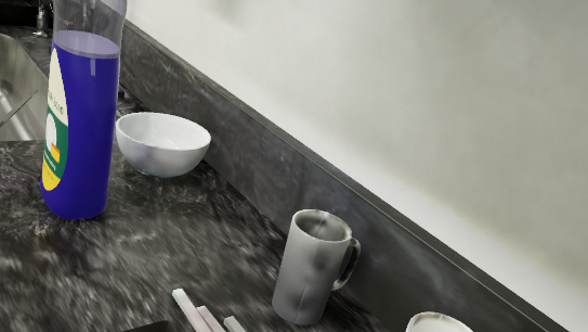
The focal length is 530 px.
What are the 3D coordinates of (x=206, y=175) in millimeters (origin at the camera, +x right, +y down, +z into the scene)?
(-118, 12, 715)

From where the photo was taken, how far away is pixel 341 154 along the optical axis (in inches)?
22.56

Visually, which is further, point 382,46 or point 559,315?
point 382,46

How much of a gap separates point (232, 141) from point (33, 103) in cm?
51.7

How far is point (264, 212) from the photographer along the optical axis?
0.655 m

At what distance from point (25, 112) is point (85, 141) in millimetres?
642

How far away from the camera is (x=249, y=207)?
66.4 cm

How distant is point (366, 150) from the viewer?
1.789 feet

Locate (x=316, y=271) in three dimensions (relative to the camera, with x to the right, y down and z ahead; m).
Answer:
(0.020, 0.091, 0.459)

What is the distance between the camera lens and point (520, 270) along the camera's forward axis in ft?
1.402

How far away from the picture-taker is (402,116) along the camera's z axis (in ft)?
1.665

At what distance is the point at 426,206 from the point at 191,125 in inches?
14.40

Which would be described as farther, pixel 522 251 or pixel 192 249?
pixel 192 249

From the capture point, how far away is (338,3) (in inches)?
22.11

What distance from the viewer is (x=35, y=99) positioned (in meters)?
0.990

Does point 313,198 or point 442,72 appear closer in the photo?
point 442,72

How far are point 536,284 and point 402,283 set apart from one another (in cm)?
12.0
